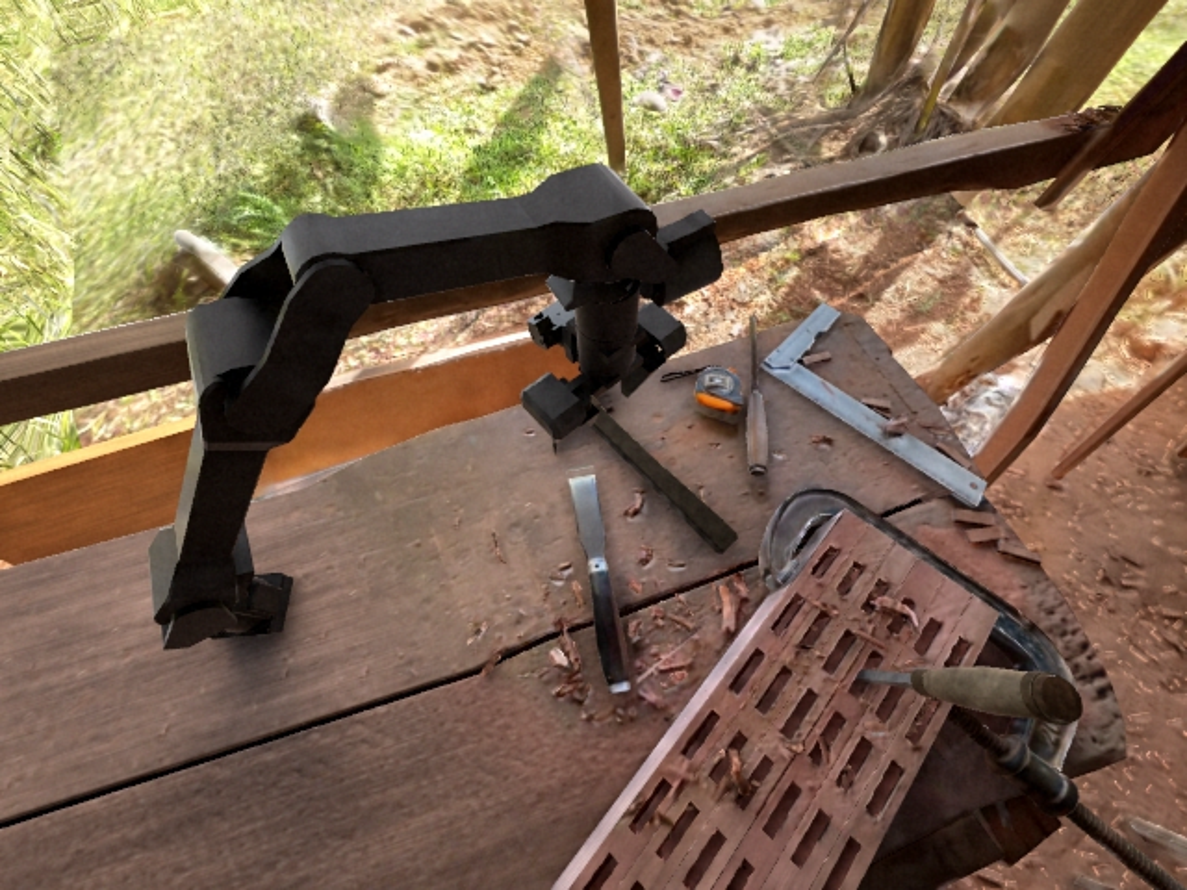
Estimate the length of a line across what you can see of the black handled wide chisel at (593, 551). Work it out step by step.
Actual size ≈ 24.0 cm
Edges: (580, 476), (619, 691)
Apparent size = √((619 − 580)² + (691 − 476)²) = 219 px
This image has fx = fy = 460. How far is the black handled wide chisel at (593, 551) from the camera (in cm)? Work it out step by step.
Distance = focal length × actual size / apparent size = 460 × 24.0 / 219 = 50.4 cm
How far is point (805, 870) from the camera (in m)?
0.350
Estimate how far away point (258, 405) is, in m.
0.263
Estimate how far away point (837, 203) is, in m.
0.700
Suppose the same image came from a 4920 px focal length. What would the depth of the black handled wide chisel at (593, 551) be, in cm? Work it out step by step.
Distance = focal length × actual size / apparent size = 4920 × 24.0 / 219 = 539.2 cm
